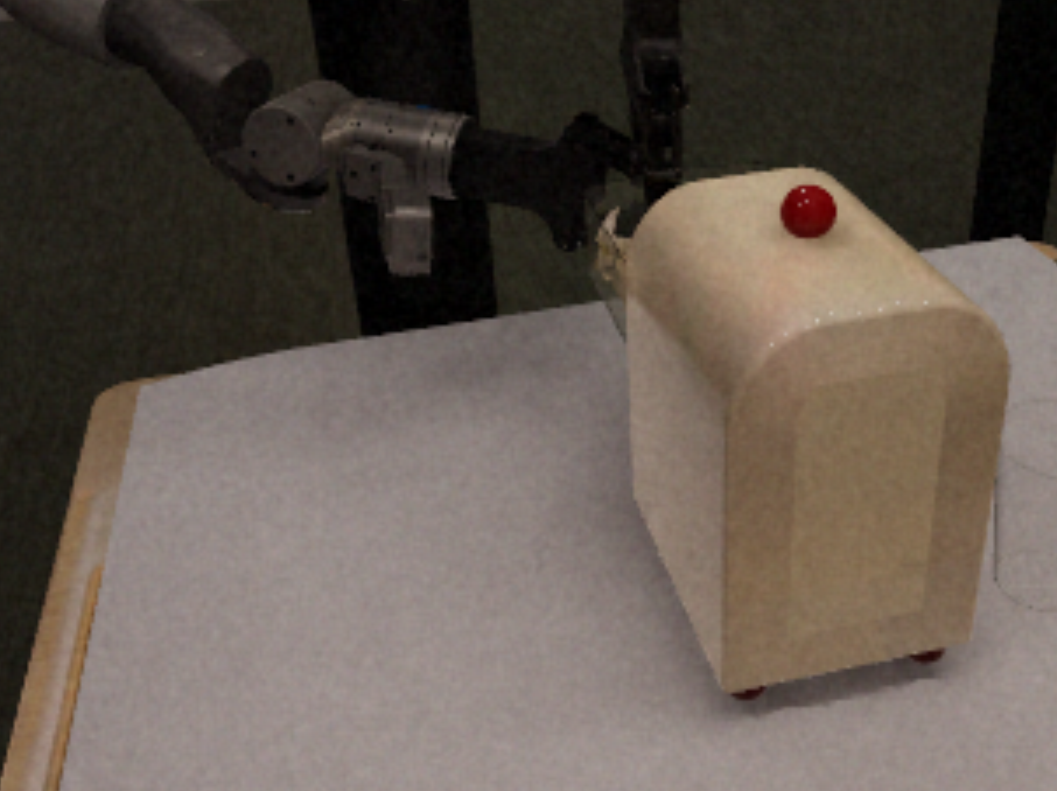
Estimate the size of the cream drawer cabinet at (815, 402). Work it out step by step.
Actual span ≈ 24.3 cm
Opposite edges: (768, 164), (868, 664)
Span in the image = sqrt((868 - 768)^2 + (664 - 164)^2) = 510 px
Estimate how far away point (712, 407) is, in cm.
47.2
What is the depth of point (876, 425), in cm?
47.1
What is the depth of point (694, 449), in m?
0.509
